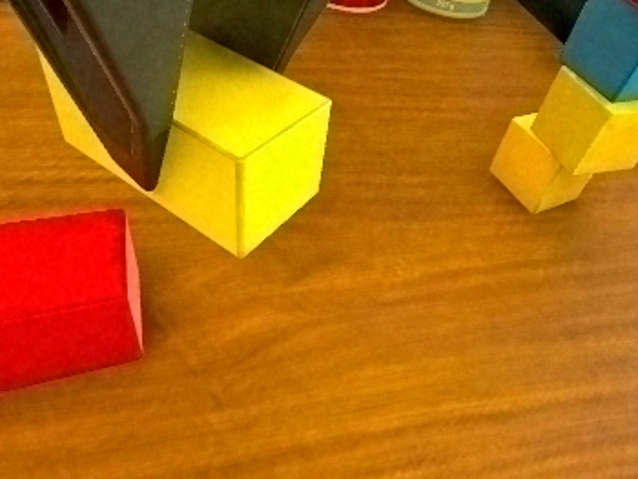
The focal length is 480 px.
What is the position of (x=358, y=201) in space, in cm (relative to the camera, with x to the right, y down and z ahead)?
(1.7, -1.7, 18.6)

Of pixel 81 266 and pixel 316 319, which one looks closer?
pixel 81 266

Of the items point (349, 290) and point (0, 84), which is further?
point (0, 84)

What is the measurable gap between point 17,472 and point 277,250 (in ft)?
0.274

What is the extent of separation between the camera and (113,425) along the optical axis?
0.130 metres

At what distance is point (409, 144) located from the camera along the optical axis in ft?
0.694

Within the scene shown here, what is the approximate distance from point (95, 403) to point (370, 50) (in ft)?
0.712

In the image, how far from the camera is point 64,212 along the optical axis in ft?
0.552

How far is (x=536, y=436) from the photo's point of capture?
5.40 inches

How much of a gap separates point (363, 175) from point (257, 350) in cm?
8.4

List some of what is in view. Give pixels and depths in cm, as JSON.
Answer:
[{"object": "yellow cube", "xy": [525, 155], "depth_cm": 18.4}, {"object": "blue cube", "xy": [635, 44], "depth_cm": 13.0}, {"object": "red rectangular block", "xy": [22, 321], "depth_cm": 11.3}, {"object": "yellow block", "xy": [624, 137], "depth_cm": 15.3}]

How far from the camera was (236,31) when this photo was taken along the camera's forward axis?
0.355 feet

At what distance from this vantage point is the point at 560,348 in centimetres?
15.5

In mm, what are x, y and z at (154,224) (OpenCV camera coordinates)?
(-54, -8, 169)

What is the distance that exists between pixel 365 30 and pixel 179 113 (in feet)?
0.725

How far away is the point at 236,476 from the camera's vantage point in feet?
0.412

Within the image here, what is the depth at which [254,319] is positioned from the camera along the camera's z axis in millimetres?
151

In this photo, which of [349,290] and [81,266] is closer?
[81,266]
